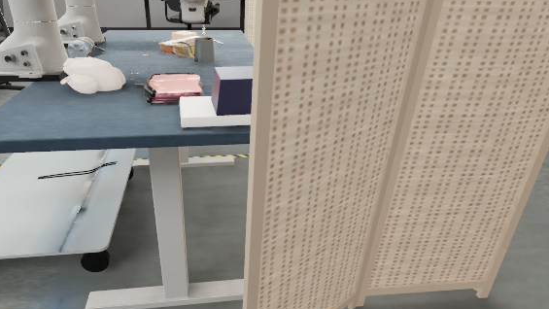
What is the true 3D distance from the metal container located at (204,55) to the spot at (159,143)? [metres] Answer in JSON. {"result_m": 0.614}
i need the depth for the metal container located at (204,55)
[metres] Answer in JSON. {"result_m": 1.200}
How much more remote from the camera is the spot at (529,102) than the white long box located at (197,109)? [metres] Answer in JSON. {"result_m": 0.283}
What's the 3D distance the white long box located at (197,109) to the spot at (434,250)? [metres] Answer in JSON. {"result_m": 0.907}
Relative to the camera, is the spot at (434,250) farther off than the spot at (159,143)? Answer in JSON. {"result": true}
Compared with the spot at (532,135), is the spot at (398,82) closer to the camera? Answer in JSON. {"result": true}
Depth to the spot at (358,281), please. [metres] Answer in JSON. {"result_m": 1.155}
